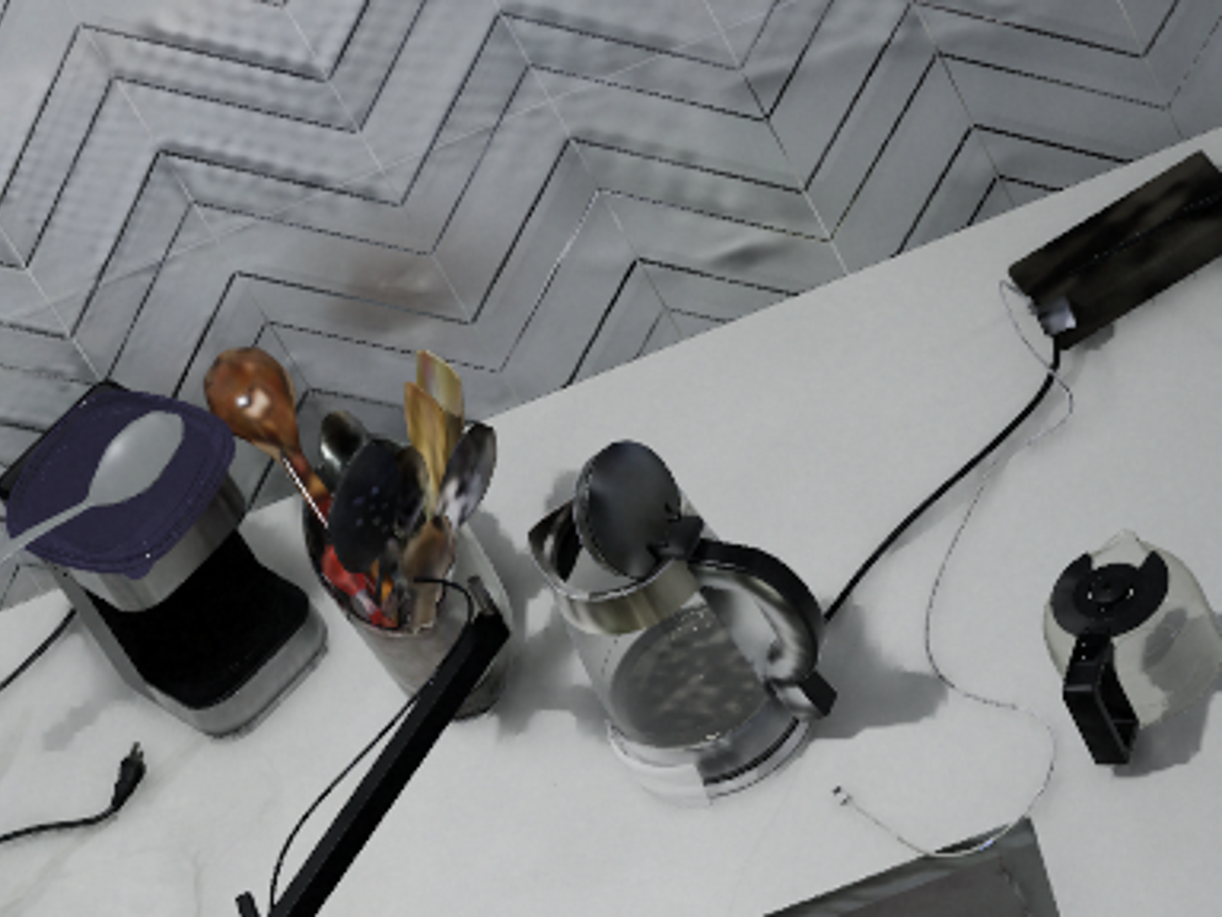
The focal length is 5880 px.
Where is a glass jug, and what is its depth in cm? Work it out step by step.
Pixel: (1121, 682)
Edges: (1086, 551), (1170, 719)
Span in the image = sqrt((1170 - 1086)**2 + (719 - 551)**2) = 188 px
Physical span ~ 14.2 cm
Depth = focal length * physical span / span in the image = 5880 * 14.2 / 188 = 444.1 cm
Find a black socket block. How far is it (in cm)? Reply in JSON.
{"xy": [1166, 230], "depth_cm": 472.7}
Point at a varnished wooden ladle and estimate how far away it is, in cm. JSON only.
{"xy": [237, 370], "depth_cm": 477.1}
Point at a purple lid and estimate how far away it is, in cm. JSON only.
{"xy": [39, 498], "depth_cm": 471.8}
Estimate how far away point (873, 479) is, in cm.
473.0
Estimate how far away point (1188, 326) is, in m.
4.699
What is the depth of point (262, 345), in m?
4.876
